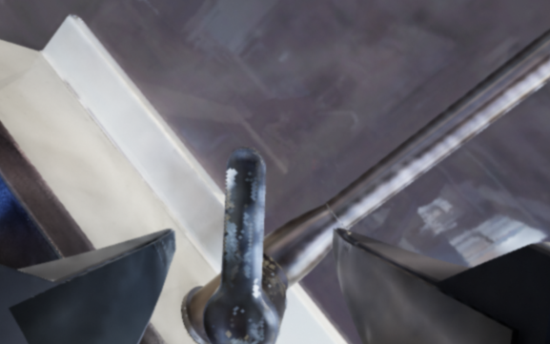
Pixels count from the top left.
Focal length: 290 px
Tell me how far it is between the faucet handle at (256, 309) and pixel (297, 227). In cm, please. Leave out the unit.
Answer:
6.7
Am I right that the faucet handle at (256, 309) is closer to the camera than pixel (35, 185), or not?
Answer:
yes
Compute the depth of pixel (436, 130) in camera coordinates. In cm, please. Leave out the unit.
Answer:
18.2
What is the depth value of pixel (38, 180)? In cm, please. Leave out the unit.
Answer:
19.9
Give me the direct distance from pixel (32, 186) to pixel (405, 288). In cm, please. Leave out the unit.
Answer:
23.4
How much distance separates the camera from pixel (405, 288)? In cm, please. Leave out the unit.
Answer:
6.3
Estimate depth: pixel (174, 212). In cm, please. Leave out the unit.
Answer:
29.6
Calculate the distance from pixel (174, 212) to pixel (38, 180). In cm, please. Leave out the unit.
Answer:
12.2
